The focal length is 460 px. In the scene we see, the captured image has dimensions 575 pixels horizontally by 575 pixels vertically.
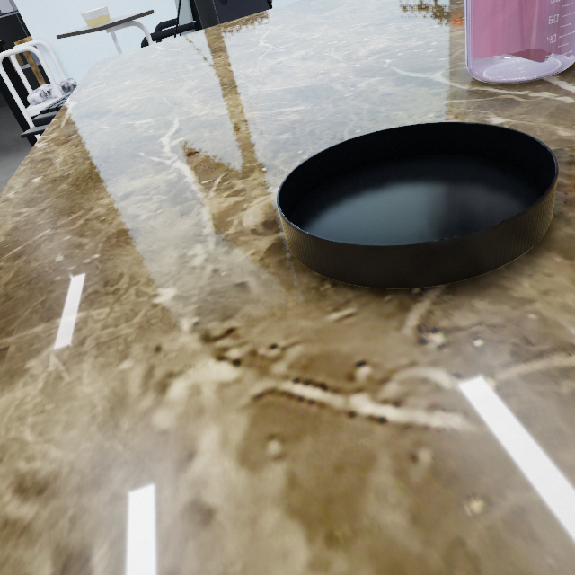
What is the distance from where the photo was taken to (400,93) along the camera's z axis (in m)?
0.268

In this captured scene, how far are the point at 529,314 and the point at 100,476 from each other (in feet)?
0.347

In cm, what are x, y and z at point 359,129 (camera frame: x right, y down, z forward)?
(3.7, -8.1, 23.6)

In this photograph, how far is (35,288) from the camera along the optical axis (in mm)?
179

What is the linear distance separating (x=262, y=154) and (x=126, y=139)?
139mm

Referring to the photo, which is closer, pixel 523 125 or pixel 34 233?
pixel 523 125

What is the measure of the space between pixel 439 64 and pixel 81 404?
0.954 feet

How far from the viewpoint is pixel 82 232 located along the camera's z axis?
213mm

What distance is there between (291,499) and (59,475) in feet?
0.181

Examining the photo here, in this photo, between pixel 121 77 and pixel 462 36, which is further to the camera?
pixel 121 77

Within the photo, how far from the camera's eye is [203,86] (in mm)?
414

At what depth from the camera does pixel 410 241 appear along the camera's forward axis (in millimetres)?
140

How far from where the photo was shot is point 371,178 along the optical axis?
0.180 m

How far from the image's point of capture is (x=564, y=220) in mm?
137

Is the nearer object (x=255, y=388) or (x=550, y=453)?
(x=550, y=453)

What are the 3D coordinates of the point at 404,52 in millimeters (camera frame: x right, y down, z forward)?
(87, -174, 343)

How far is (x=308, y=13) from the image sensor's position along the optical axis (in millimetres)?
646

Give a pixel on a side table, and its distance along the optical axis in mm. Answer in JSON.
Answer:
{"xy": [116, 23], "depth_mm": 1576}
